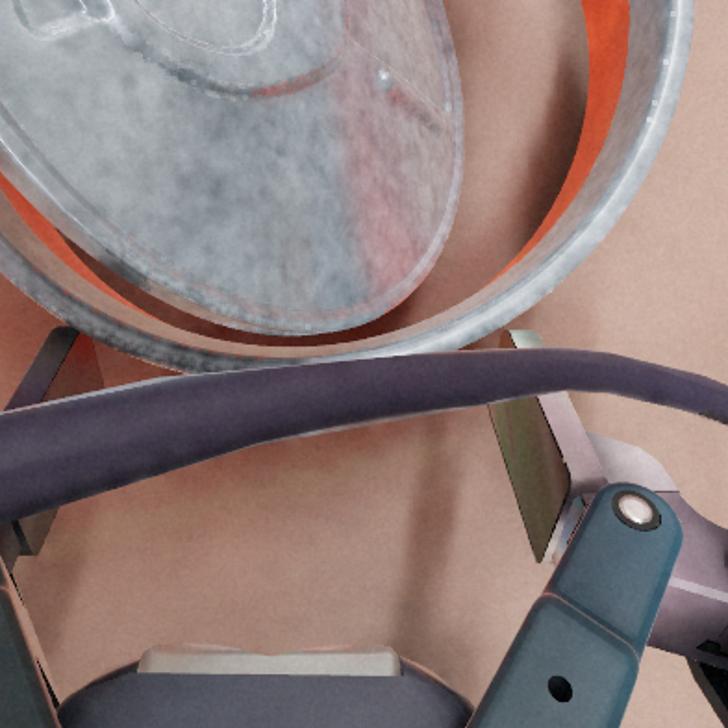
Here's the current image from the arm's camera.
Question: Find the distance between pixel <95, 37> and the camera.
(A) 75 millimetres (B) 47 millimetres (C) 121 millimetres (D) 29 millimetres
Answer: A

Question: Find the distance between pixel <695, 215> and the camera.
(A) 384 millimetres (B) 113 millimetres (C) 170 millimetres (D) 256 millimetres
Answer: C

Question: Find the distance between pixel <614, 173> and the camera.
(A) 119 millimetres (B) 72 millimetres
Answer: A

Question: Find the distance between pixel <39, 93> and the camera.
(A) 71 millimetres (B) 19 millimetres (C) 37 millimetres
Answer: A

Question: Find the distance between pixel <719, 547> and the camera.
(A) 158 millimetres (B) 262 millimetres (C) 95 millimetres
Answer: C

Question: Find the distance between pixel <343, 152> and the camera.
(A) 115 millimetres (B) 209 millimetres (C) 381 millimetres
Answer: A

